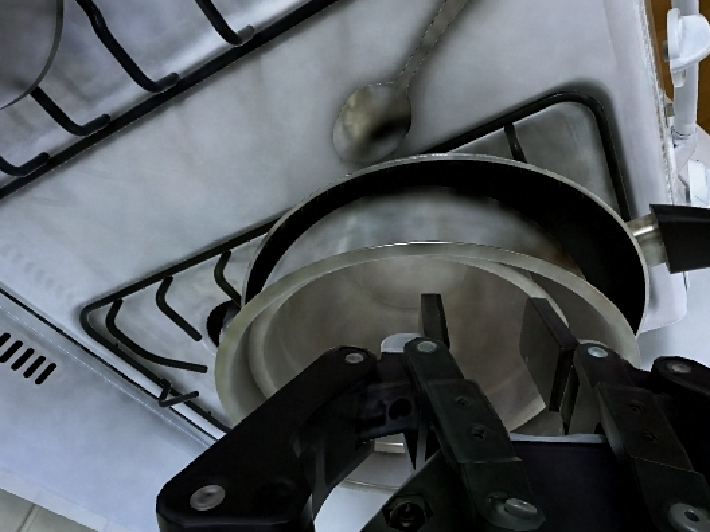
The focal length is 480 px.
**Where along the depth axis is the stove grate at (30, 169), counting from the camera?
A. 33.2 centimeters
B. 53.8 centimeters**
A. 33.2 centimeters

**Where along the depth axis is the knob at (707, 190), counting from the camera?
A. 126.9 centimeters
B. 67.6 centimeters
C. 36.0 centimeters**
C. 36.0 centimeters

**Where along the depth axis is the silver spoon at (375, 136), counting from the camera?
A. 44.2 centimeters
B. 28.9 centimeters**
B. 28.9 centimeters

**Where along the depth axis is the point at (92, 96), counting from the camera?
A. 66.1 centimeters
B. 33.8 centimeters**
B. 33.8 centimeters

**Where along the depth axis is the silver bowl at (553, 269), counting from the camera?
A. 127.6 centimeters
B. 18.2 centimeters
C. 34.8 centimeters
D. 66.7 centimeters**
B. 18.2 centimeters

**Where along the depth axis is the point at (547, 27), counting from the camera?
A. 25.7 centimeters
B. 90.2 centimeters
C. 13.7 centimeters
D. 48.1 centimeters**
A. 25.7 centimeters

